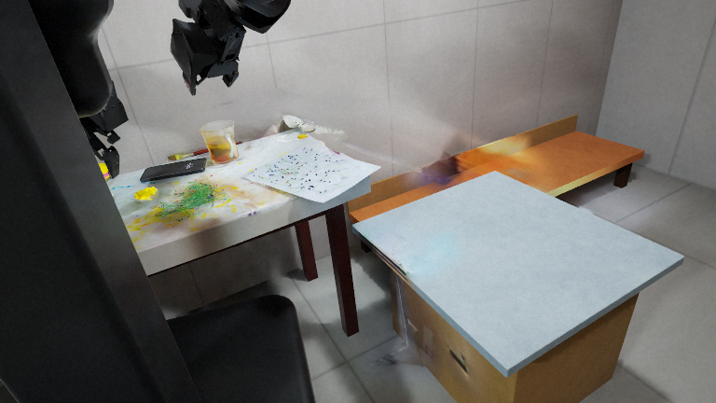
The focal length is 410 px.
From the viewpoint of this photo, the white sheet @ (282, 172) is 104 centimeters away.
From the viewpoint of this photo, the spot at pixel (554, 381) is 88 centimeters away.
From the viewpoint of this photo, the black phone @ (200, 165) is 111 centimeters away.
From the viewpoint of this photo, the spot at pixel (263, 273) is 150 centimeters away.
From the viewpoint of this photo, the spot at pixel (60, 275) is 47 centimeters away.
